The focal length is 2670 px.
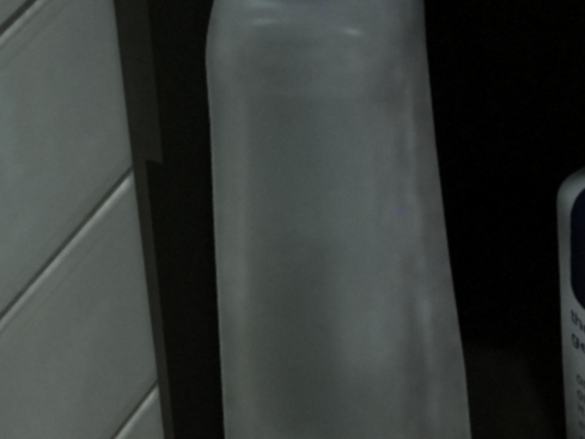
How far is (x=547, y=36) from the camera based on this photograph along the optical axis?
884 mm

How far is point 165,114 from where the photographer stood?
2.336 feet

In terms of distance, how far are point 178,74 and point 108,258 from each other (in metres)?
0.060

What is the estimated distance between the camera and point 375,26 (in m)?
0.647

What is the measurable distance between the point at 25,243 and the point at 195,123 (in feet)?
0.192

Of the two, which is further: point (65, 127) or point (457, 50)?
point (457, 50)

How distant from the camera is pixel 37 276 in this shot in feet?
2.289

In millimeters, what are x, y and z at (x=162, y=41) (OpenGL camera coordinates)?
(-34, 47, -699)

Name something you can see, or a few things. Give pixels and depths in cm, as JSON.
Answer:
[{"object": "tall white bottle", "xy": [347, 172], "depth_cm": 66.4}]

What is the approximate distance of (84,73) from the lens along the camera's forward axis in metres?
0.697

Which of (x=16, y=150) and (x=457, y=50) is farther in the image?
(x=457, y=50)

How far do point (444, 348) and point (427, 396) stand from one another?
0.077ft

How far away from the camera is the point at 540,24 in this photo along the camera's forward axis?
2.897 feet

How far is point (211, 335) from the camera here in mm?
749

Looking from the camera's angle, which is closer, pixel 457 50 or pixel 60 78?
pixel 60 78

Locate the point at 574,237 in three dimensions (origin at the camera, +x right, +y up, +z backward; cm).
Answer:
(7.7, -0.5, -73.0)

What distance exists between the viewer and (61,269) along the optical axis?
0.706 m

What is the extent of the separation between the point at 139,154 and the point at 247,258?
0.055 meters
